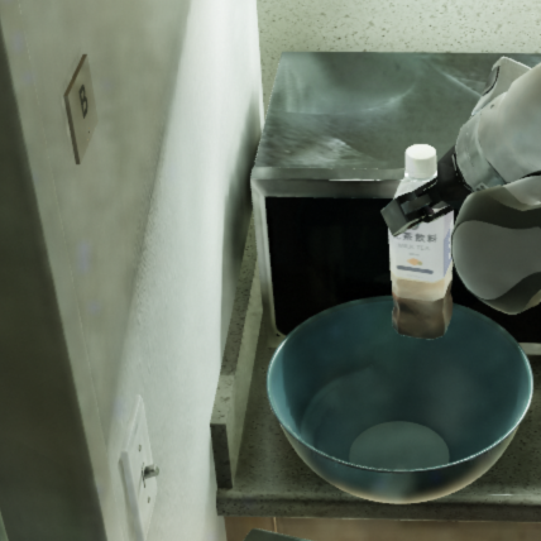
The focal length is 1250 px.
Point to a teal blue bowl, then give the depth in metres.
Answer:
(396, 401), 1.515 metres

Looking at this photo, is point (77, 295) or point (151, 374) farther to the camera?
point (151, 374)

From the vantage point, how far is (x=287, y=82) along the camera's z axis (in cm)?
162.6

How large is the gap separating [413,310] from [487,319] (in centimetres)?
17.6

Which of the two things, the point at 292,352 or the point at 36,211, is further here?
the point at 292,352

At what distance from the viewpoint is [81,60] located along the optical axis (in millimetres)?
838

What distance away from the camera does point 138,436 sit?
1.00 meters

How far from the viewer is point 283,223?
1.47 meters

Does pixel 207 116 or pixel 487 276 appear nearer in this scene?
pixel 487 276

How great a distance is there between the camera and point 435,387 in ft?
4.94

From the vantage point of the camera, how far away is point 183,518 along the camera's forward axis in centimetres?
123.3

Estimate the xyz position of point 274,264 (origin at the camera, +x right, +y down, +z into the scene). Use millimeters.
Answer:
(5, -7, 1508)

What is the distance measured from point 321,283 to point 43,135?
2.681 feet

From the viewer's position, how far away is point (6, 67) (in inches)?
26.27

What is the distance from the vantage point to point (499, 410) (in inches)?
56.37

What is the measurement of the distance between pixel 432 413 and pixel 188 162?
0.47 m

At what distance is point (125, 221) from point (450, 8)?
86.7 centimetres

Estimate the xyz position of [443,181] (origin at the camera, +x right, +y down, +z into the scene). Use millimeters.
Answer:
(158, -82, 1145)
